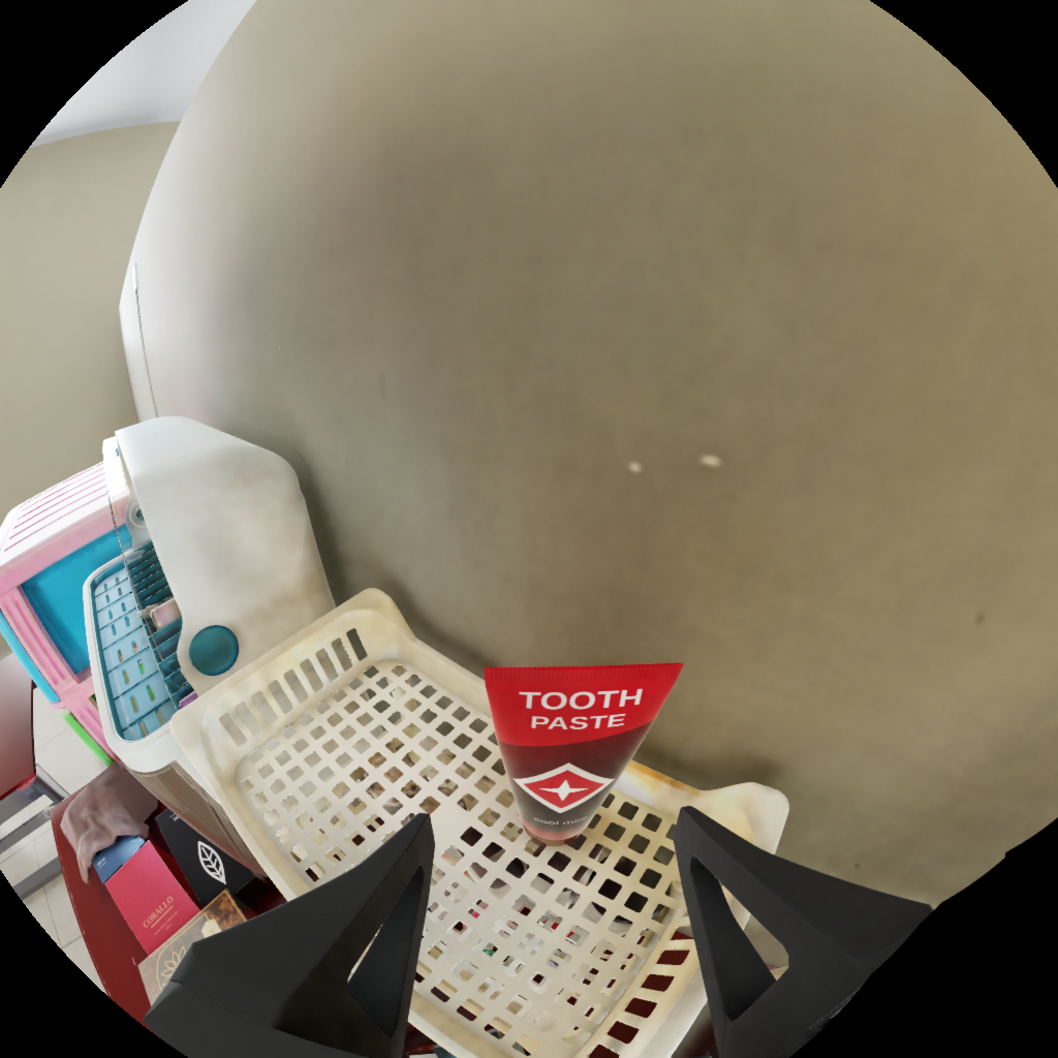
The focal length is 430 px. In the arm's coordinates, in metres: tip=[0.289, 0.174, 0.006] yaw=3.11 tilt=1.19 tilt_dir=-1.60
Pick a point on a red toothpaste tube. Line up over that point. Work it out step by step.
Red toothpaste tube: at (569, 772)
Where the gripper would land: (546, 897)
Error right in the picture ≈ 0.005 m
Error up in the picture ≈ 0.026 m
Picture right, in the arm's axes = (cos(yaw), sin(yaw)) = (cos(3.11), sin(3.11)) = (-1.000, 0.032)
Picture up, in the arm's axes = (-sin(yaw), cos(yaw)) = (-0.032, -1.000)
Move = error right * picture right + error up * picture up = 0.005 * (-1.000, 0.032) + 0.026 * (-0.032, -1.000) = (-0.006, -0.026) m
Goal = tip + move = (0.289, 0.174) + (-0.006, -0.026) = (0.283, 0.148) m
Distance to move = sqrt((-0.006)^2 + (-0.026)^2) = 0.027 m
Lined up before the move (within 0.02 m)? 0.027 >= 0.02, so no
